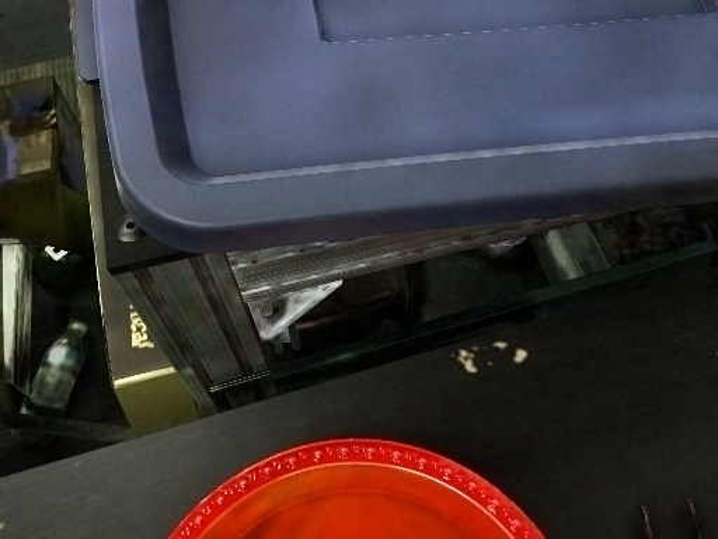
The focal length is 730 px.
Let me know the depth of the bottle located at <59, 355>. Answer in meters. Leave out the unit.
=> 1.146
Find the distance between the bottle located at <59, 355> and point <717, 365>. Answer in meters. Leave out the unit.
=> 1.021
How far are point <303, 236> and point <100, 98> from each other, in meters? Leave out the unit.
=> 0.166
